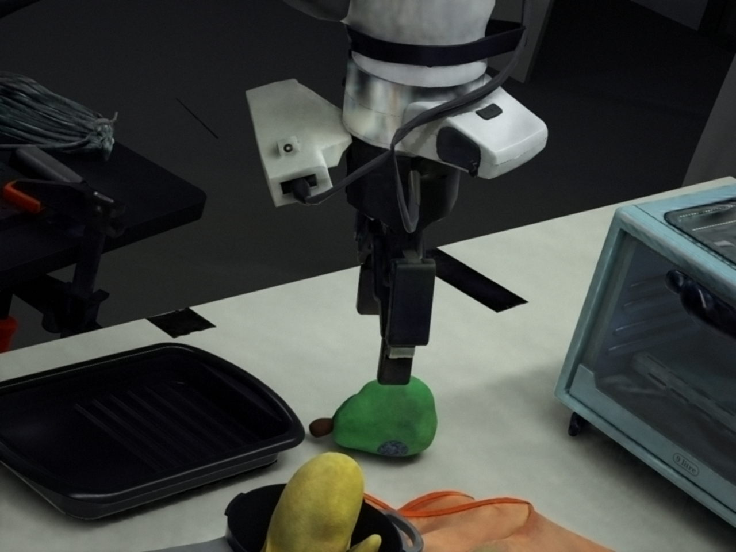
The black baking tray @ (181,432) and the spot at (480,157): distance? [metres] No need to be exact.
0.4
Camera distance of the black baking tray @ (181,432)? [metres] No need to be exact.
1.7
Who's closer to the camera, the spot at (310,413) or the spot at (358,546)?
spot at (358,546)
How far apart, point to point, are the pear toy @ (378,406) and the spot at (288,142)? [metres] No need to be exact.
0.4
In this picture, how far from the camera is the pear toy @ (378,406)? [metres] No need to be exact.
1.7
Compared to the spot at (402,309), how much farther from the lens is the spot at (329,379)? [metres] No need to be exact.
0.4
how about the spot at (133,466), is it farther than 3.4 m from the camera
No
